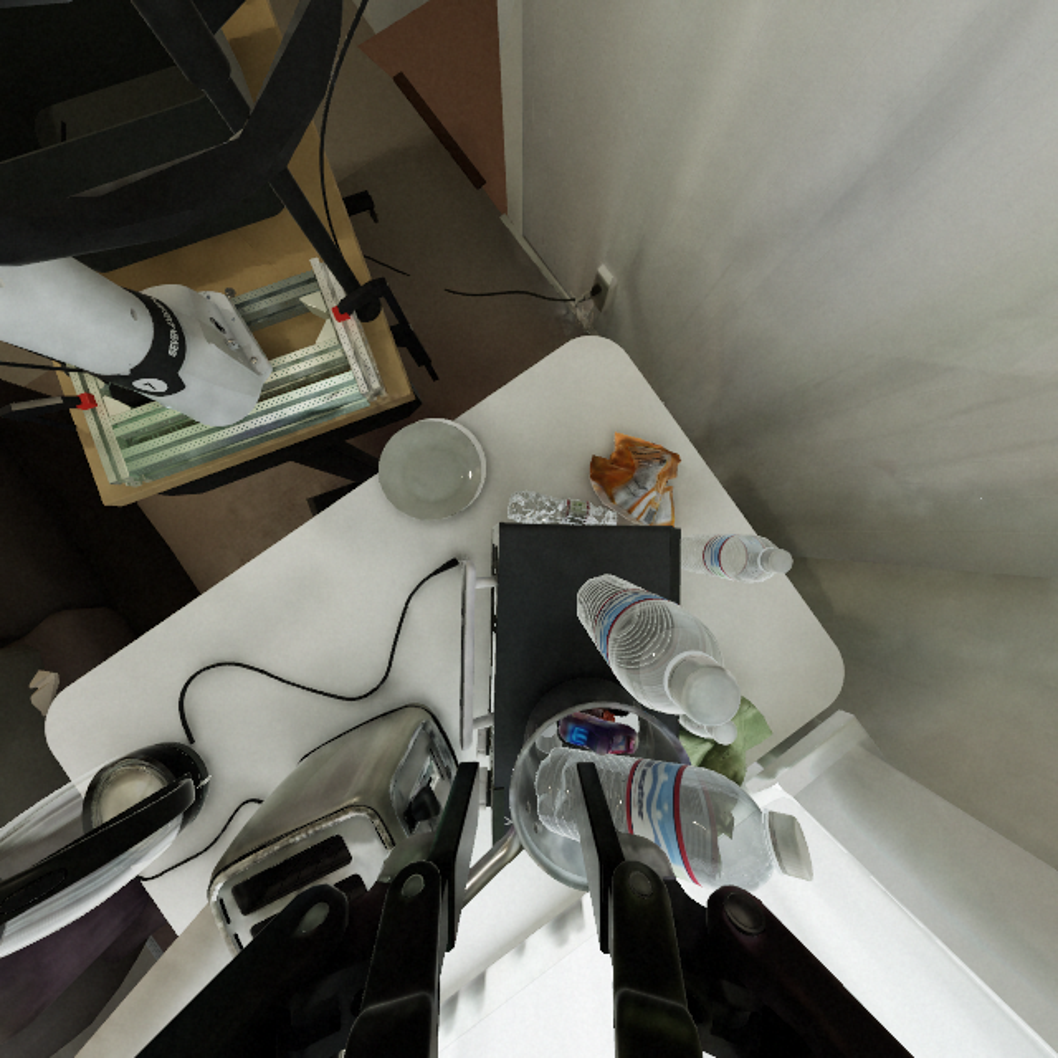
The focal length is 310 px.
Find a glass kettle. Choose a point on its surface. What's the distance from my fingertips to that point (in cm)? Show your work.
Where the fingertips would meet: pixel (526, 785), depth ~ 11.3 cm
Glass kettle: pixel (136, 800), depth ~ 42.6 cm
Ahead = object depth - fingertip depth = 42.6 - 11.3 = 31.3 cm
Right of the fingertips ~ -54.5 cm
Down from the fingertips ~ 28.3 cm
Straight-line distance = sqrt(ahead**2 + right**2 + down**2) = sqrt(31.3**2 + (-54.5)**2 + 28.3**2) = 68.9 cm
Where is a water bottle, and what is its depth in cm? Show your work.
Location: (718, 548)
Edges: (729, 534), (729, 578)
Size in pixels = 578 - 534 = 44 px
Physical size ~ 5.8 cm
Depth = focal length * physical size / size in pixels = 310 * 5.8 / 44 = 40.9 cm
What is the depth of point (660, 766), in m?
0.239
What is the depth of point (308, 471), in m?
1.274
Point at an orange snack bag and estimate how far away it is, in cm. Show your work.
Location: (615, 478)
Edges: (590, 474), (667, 482)
Size in pixels = sqrt((667 - 590)**2 + (482 - 474)**2) = 77 px
Physical size ~ 12.3 cm
Depth = focal length * physical size / size in pixels = 310 * 12.3 / 77 = 49.5 cm
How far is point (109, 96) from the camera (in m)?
0.577
